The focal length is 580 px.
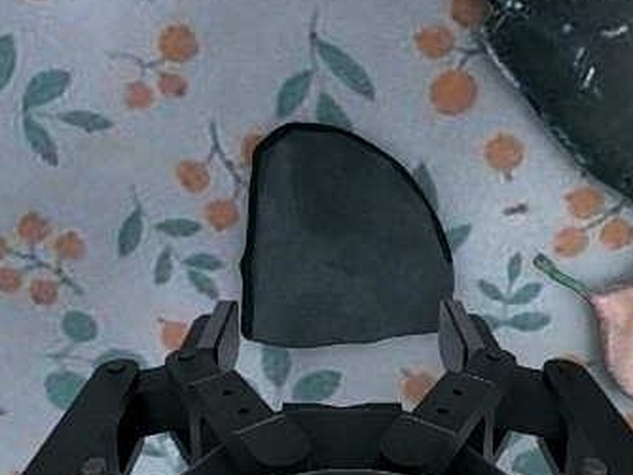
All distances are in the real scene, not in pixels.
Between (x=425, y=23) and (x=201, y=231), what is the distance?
182 millimetres

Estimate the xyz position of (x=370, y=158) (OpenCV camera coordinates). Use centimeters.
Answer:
(3.2, -4.7, 33.3)

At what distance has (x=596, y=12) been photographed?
0.979ft

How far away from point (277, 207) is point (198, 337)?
16.2 centimetres

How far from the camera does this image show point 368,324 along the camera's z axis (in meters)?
0.371

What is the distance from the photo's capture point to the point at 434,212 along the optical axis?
1.131 feet

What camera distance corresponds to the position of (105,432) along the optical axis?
0.478ft

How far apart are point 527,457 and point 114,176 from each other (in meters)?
0.325

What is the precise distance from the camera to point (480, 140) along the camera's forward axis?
337 mm

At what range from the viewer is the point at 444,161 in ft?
1.120

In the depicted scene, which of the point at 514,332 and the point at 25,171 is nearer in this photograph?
the point at 25,171

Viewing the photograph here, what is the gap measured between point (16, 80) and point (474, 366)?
0.992 ft

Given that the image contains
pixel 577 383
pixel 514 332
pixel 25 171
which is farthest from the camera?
pixel 514 332

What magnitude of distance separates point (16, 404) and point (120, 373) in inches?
11.12

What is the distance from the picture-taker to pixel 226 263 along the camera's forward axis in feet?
1.200

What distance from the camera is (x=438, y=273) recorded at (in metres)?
0.354

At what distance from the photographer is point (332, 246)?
0.355 metres

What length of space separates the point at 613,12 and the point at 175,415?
11.53 inches

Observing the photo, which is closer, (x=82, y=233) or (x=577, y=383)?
(x=577, y=383)

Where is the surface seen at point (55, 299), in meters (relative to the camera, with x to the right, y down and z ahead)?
(-0.164, 0.038, 0.376)

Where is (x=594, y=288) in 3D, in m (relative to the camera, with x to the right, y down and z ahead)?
(0.171, 0.030, 0.359)

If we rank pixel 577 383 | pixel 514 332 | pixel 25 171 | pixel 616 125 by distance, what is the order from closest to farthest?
1. pixel 577 383
2. pixel 616 125
3. pixel 25 171
4. pixel 514 332
